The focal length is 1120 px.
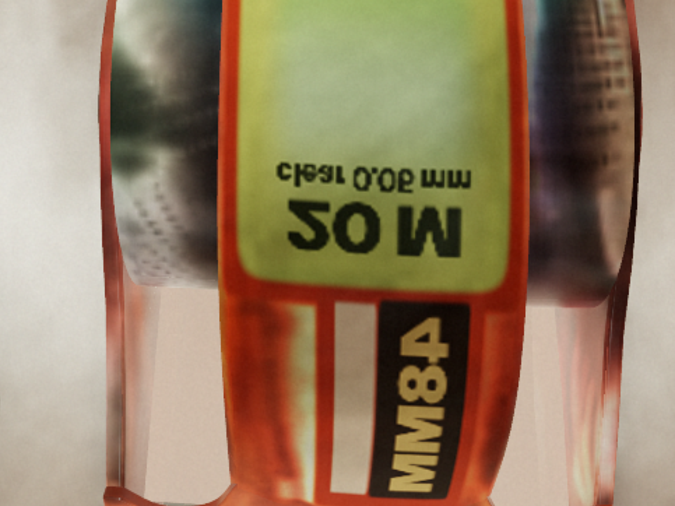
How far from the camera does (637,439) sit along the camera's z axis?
0.528 ft

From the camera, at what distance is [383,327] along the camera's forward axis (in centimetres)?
10.4

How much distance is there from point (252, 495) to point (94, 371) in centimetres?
5.6

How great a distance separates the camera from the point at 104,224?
12.3cm

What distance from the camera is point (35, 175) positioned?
0.533 feet

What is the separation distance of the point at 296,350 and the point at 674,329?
75mm

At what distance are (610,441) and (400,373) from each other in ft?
0.10

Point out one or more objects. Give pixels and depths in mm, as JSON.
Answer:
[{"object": "orange red tape dispenser", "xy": [470, 125], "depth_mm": 98}]

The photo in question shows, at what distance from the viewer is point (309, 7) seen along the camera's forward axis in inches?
3.87

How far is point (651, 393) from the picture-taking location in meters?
0.16

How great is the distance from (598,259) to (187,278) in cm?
4.4

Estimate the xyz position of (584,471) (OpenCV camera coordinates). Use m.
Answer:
(0.029, 0.025, 0.130)

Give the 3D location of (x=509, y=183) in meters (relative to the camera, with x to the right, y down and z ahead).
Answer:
(0.015, -0.006, 0.099)

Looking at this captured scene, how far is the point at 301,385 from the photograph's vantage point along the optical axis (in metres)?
0.11

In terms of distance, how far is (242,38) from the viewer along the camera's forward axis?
99mm
